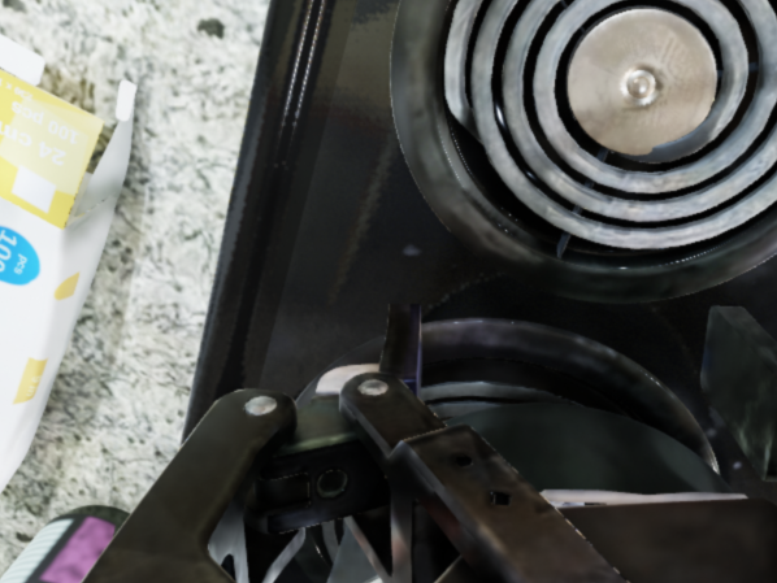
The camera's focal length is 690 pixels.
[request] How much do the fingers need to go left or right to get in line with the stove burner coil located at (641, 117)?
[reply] Right: 48 mm
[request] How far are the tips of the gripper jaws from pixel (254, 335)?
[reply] 213 mm
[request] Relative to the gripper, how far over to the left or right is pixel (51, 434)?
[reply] Left: 289 mm
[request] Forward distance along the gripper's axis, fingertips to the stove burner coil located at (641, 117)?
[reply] 112 mm
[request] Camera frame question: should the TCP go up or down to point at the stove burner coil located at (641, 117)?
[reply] Up
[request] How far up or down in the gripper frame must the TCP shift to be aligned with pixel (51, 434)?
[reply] Down: 192 mm
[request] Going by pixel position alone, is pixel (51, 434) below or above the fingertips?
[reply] Below
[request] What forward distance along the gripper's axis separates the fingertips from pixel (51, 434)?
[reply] 244 mm
